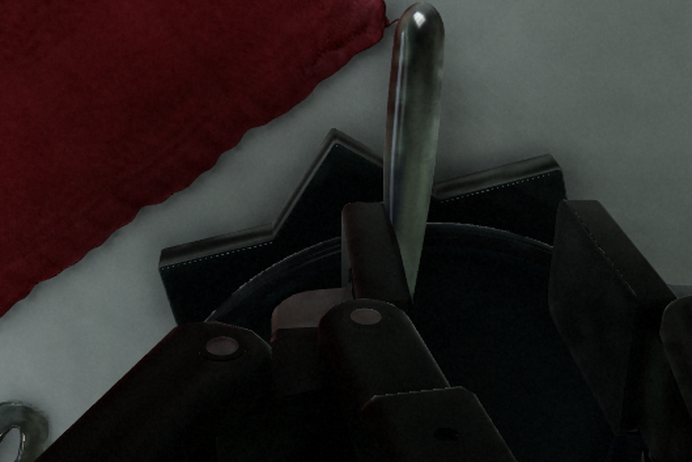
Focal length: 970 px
### Check whether the silver spoon sits less than 12cm away from the jaw tips. Return a boolean.
false

### Compute the distance along the gripper's forward axis from the finger tips to the fork. Answer in a sentence.
The remaining forward travel before the fingers are even with the fork is 3cm.

### what is distance of pixel (359, 157) to the camera
Answer in a sentence.
From where the picture was taken, pixel (359, 157) is about 23cm away.

